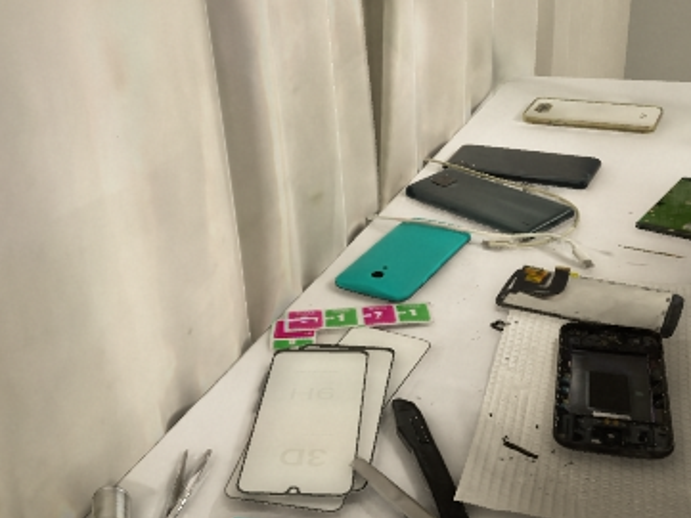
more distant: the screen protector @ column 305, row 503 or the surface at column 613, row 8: The surface at column 613, row 8.
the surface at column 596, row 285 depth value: 27.2 inches.
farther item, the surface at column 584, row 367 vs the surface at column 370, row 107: The surface at column 370, row 107.
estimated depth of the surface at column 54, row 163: 17.3 inches.
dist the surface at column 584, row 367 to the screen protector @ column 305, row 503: 9.0 inches.
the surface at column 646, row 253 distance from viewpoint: 29.5 inches.
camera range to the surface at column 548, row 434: 21.2 inches.
